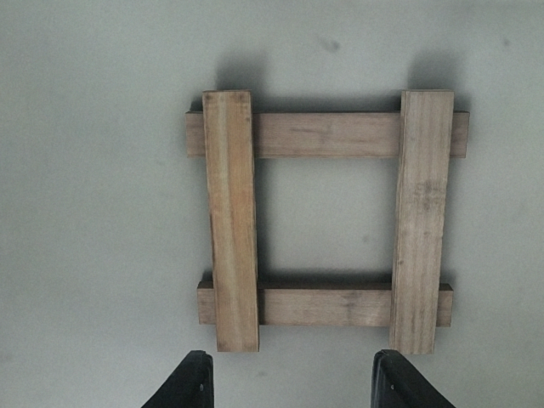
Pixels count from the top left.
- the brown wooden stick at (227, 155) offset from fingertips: 0.02 meters left / 0.04 meters up / 0.08 meters forward
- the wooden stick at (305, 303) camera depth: 0.21 meters
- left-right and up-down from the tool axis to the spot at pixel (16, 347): 0.13 meters left / 0.05 meters down
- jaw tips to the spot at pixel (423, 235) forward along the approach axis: 0.08 meters
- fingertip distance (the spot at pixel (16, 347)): 0.17 meters
